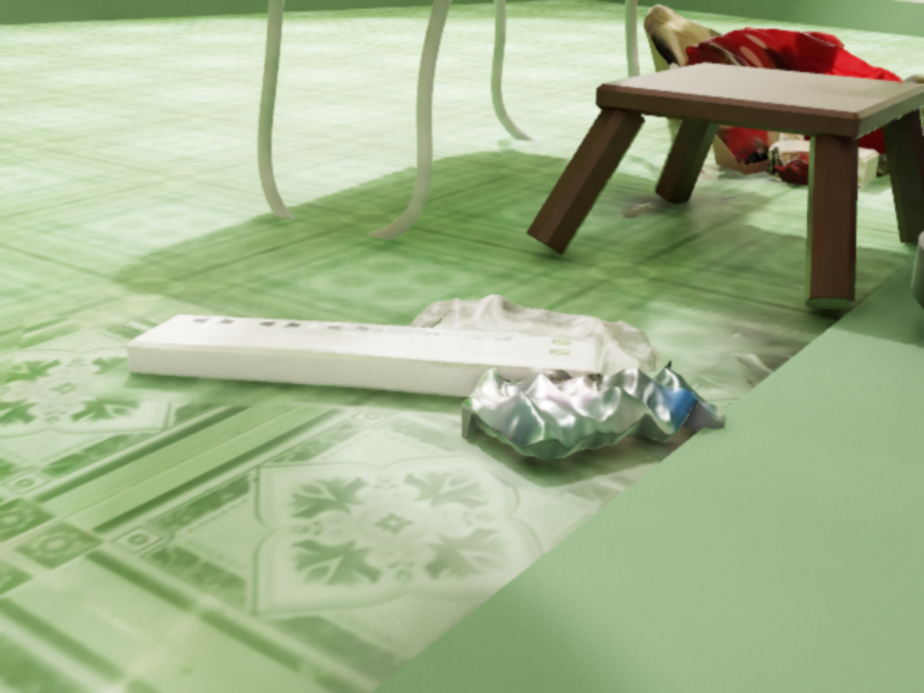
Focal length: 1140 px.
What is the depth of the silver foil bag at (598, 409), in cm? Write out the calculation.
Real size ~ 17.0 cm
Edges: (462, 416), (714, 404)
Apparent size = sqrt((714 - 462)**2 + (416 - 404)**2) = 252 px
Depth = focal length * real size / apparent size = 1140 * 17.0 / 252 = 76.9 cm
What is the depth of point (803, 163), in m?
1.44
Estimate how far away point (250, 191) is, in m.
1.38
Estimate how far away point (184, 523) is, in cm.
64.6
